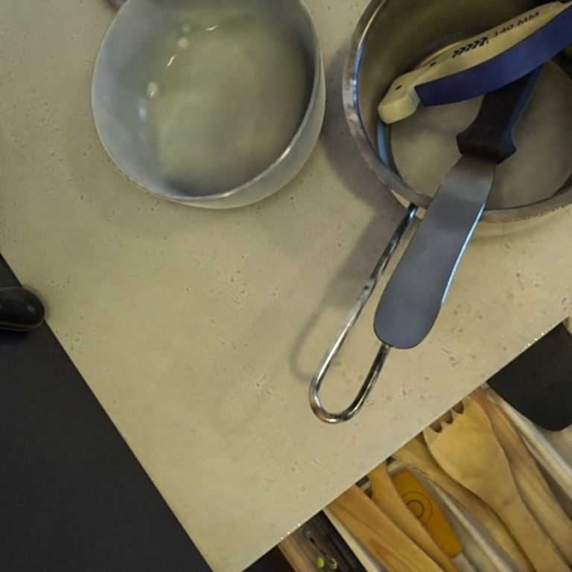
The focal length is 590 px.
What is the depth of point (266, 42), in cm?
48.3
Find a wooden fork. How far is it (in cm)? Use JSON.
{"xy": [471, 447], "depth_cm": 51.6}
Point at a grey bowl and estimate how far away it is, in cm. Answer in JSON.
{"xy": [226, 141], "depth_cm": 48.5}
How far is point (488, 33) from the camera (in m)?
0.400
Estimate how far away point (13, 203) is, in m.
0.540
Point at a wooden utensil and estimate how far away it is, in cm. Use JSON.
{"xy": [412, 525], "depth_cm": 53.4}
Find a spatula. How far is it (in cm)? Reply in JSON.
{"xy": [495, 119], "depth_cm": 36.3}
